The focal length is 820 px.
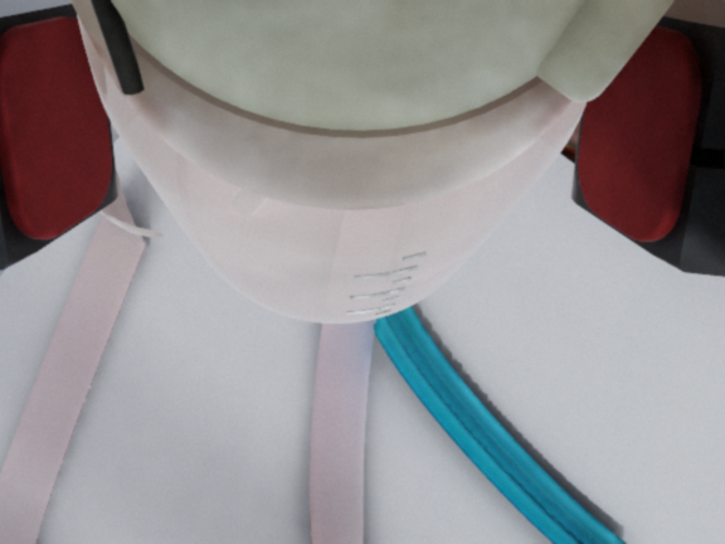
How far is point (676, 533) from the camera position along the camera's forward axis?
0.375 m

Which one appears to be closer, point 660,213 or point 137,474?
point 660,213

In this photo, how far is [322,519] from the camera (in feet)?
1.172

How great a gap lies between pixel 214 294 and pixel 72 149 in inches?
9.66

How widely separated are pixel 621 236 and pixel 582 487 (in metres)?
0.119

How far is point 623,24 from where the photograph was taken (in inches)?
3.62

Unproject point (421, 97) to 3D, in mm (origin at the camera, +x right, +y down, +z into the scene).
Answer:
(7, -20, 94)

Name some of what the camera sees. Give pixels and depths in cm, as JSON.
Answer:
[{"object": "pale pink strap", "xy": [23, 496], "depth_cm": 36.3}, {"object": "teal blue strip", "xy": [502, 453], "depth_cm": 36.9}, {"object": "translucent pale pink bottle", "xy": [314, 238], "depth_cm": 13.3}]

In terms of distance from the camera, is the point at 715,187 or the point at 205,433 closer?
the point at 715,187

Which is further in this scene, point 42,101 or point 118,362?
point 118,362

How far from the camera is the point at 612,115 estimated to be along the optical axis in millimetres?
143

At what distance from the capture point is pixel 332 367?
373mm

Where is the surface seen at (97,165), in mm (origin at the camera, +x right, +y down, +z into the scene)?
(-48, -19, 148)

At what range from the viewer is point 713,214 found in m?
0.128

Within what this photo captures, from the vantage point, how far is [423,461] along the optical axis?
0.375m

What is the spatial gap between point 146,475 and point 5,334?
3.63 inches

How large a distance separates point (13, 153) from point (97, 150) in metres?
0.025

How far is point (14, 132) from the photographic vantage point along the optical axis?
0.405 ft
